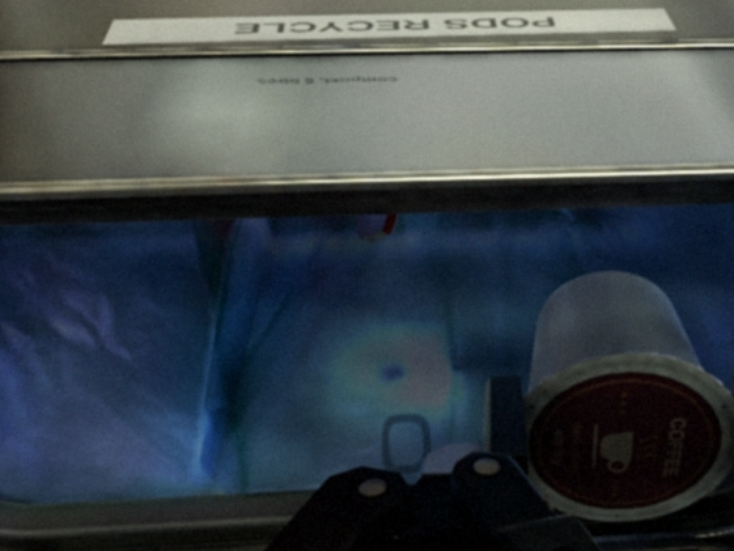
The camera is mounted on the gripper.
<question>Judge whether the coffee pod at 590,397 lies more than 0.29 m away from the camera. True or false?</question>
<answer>false</answer>
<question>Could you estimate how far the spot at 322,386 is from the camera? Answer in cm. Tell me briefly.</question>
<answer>The estimated depth of the spot at 322,386 from the camera is 23.0 cm.</answer>
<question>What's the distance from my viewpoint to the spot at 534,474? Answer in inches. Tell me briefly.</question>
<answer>The camera sees the spot at 534,474 at a depth of 6.4 in.</answer>
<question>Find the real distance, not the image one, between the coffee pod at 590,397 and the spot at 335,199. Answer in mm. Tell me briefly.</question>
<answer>The distance separating the coffee pod at 590,397 and the spot at 335,199 is roughly 66 mm.</answer>
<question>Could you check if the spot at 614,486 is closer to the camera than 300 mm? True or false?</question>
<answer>true</answer>
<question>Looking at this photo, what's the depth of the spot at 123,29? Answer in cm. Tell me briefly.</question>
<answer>From where the picture was taken, the spot at 123,29 is about 17.1 cm away.</answer>
